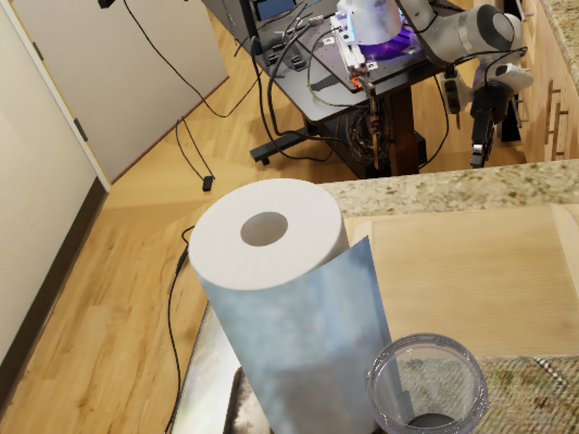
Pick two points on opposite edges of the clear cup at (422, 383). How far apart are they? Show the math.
True size ≈ 10.1 cm
Edges: (368, 383), (486, 383)
Size in the image = 486 − 368 = 118 px
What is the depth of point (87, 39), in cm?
250.2
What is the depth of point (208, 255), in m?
0.519
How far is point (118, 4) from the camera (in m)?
2.590
